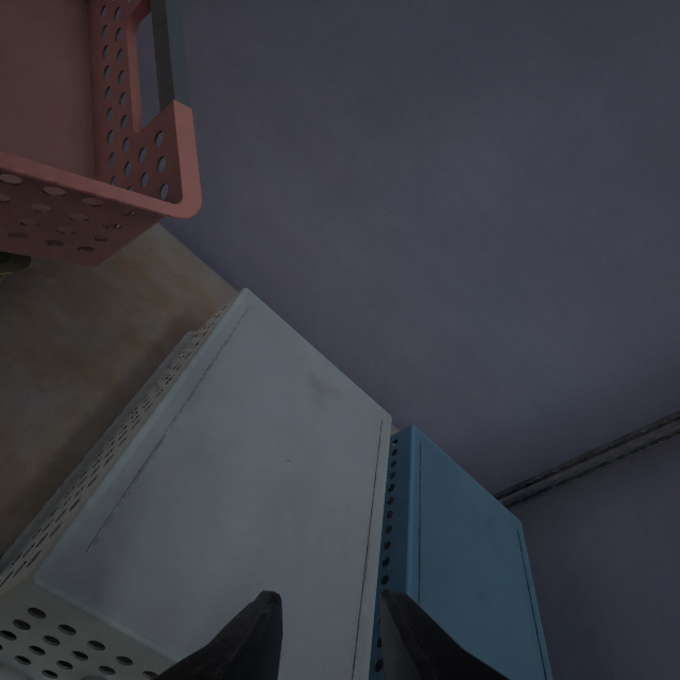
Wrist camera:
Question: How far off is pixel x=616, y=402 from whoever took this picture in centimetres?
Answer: Roughly 56 cm from the viewpoint.

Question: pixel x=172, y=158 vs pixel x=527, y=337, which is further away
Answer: The more distant is pixel x=527, y=337.

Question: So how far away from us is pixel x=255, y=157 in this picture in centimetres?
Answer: Pixel x=255, y=157 sits about 47 cm away.

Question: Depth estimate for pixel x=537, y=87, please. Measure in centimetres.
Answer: Roughly 41 cm from the viewpoint.

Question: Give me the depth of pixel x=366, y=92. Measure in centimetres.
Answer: It's roughly 43 cm from the lens.

